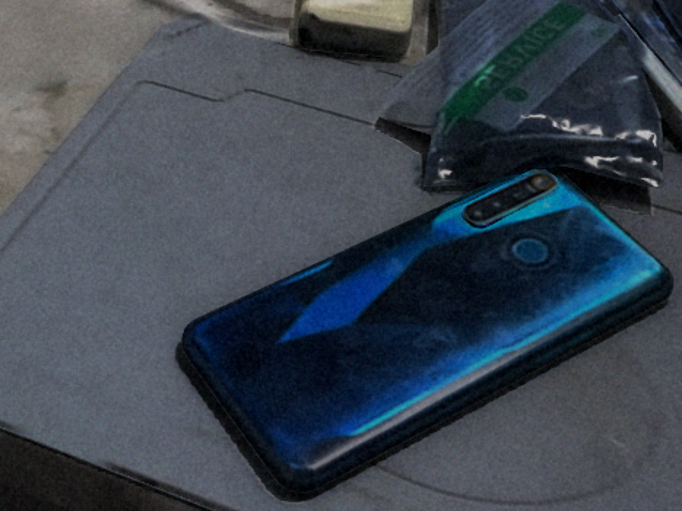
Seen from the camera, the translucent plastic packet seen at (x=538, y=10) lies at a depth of 0.559 meters.
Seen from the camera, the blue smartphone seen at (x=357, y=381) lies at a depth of 0.433 meters.
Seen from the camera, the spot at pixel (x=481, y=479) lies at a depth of 0.421 meters.
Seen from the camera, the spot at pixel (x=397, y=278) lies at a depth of 0.465 meters.
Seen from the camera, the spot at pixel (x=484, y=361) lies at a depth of 0.442 meters.
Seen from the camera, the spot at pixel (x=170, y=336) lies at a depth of 0.454 meters.
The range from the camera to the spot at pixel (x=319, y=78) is 0.553 meters.
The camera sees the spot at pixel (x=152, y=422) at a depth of 0.429 meters.
